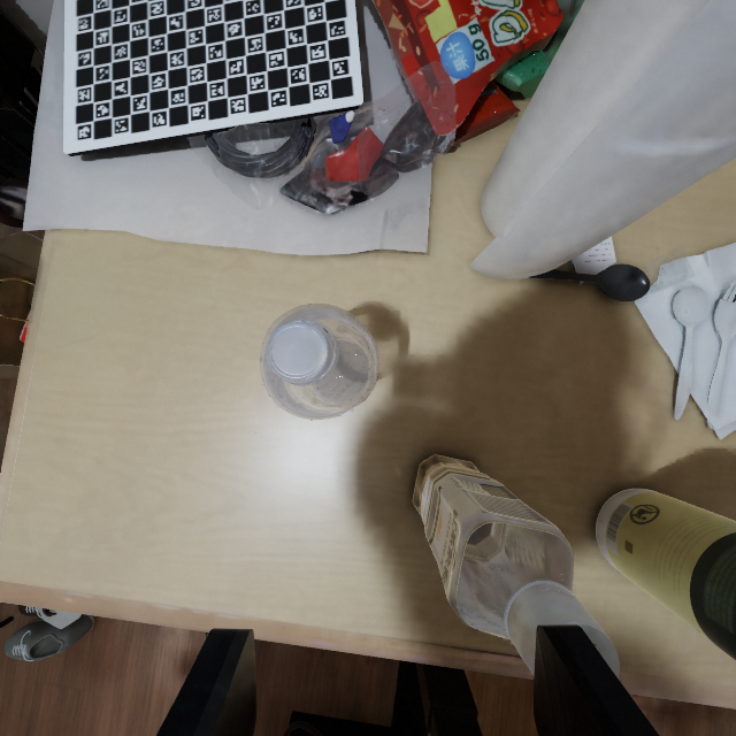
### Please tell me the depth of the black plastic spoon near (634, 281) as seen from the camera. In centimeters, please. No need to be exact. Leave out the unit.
34

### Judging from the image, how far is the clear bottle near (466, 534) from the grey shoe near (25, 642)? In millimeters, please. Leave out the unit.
1505

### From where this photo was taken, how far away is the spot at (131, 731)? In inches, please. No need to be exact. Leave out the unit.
41

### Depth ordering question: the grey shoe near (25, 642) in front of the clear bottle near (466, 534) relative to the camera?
no

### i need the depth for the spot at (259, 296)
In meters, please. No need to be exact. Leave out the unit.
0.35

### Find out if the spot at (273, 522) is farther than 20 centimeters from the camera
yes

